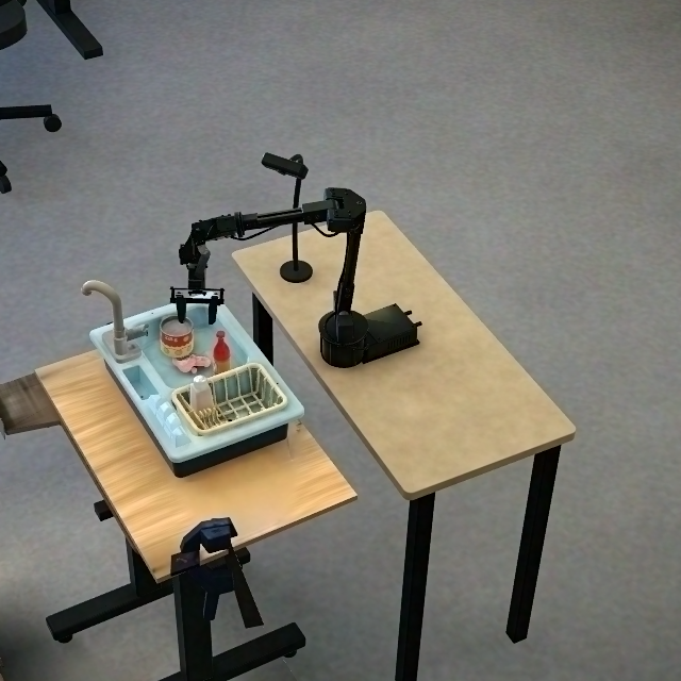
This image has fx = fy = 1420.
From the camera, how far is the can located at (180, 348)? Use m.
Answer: 2.77 m.
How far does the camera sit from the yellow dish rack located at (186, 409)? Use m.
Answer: 2.65 m.
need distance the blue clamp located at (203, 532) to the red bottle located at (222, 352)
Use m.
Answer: 0.42 m.
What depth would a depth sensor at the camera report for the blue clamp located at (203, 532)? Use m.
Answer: 2.40 m.
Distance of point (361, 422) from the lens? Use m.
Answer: 2.74 m.
